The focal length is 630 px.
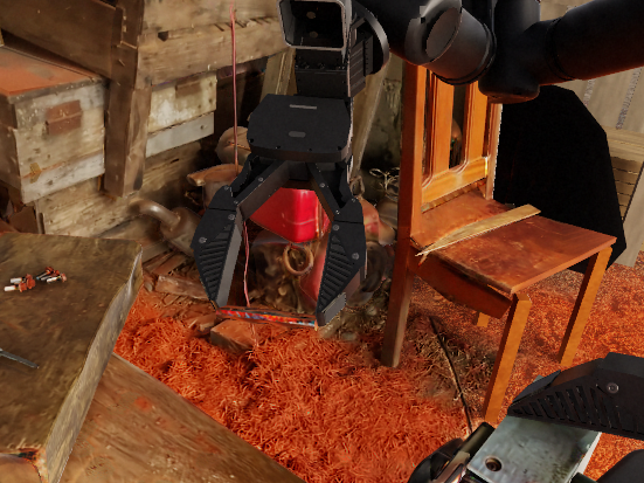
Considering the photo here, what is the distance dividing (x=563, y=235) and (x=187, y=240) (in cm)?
117.5

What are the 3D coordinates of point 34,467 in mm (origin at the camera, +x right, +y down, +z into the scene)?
(-249, 195, 548)

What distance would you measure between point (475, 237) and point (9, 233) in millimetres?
1132

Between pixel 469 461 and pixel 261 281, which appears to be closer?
pixel 469 461

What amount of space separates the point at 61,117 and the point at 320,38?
1413mm

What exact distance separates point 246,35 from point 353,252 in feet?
5.928

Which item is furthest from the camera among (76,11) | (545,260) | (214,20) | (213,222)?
(214,20)

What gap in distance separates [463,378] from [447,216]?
0.498 meters

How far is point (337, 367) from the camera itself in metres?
1.812

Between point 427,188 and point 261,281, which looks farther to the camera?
point 261,281

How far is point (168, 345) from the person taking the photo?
185.4 centimetres

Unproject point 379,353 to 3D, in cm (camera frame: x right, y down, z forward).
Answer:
(17.6, 34.5, 192.0)

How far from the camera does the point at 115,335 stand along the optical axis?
0.772 meters

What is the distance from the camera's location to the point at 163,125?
6.648ft

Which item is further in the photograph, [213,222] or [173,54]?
[173,54]

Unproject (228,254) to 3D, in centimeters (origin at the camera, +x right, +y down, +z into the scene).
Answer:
(-6.8, 0.9, 46.1)

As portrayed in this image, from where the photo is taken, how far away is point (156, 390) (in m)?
0.713

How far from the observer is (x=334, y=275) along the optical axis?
0.444 meters

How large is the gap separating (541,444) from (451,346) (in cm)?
142.7

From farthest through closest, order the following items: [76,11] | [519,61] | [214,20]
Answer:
[214,20], [76,11], [519,61]

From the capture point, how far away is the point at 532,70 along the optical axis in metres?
0.761

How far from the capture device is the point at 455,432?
1654 millimetres

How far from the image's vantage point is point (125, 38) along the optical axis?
166.0cm
